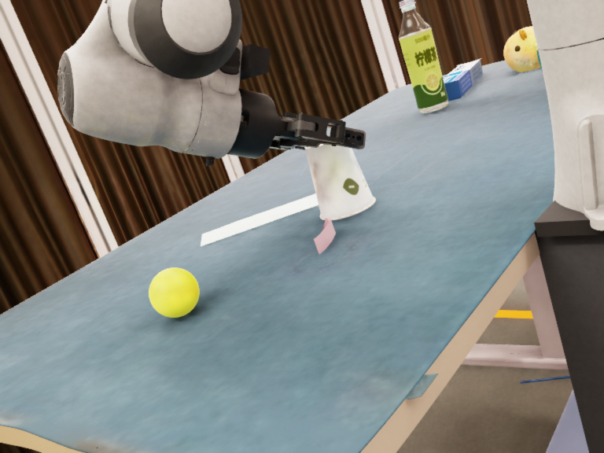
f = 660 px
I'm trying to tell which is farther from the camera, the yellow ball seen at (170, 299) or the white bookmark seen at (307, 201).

the white bookmark

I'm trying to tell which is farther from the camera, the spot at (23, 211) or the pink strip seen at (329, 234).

the spot at (23, 211)

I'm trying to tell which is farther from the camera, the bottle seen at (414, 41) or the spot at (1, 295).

the spot at (1, 295)

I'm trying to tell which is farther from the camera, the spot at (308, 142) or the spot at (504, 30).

the spot at (504, 30)

